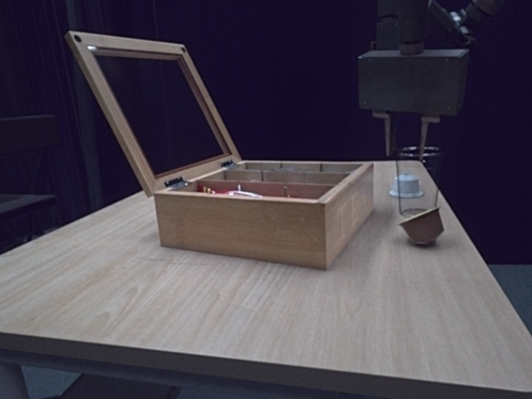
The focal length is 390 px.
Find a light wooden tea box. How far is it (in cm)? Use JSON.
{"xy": [331, 208], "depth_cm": 41.6}
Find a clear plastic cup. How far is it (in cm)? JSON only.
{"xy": [426, 175], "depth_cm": 53.1}
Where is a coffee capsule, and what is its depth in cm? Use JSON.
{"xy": [425, 233], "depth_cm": 44.5}
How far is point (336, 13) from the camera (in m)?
1.728
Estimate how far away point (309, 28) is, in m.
1.789
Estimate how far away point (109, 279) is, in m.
0.434
